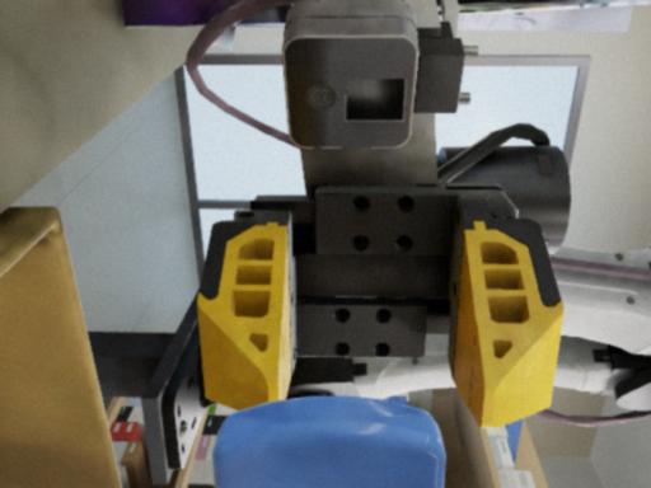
Operator: What's the camera depth reading for point column 370, row 106? Round it.
Robot: around 21 cm
Operator: What is the true 3D distance from point column 370, row 106 to point column 80, row 320? Round it.
Robot: around 19 cm
Operator: I'm wondering how far point column 327, row 461 is from point column 286, row 202. Round it.
Robot: around 16 cm
Operator: Please determine how far apart point column 280, row 303 and point column 418, row 355 are. Round it.
Robot: around 9 cm
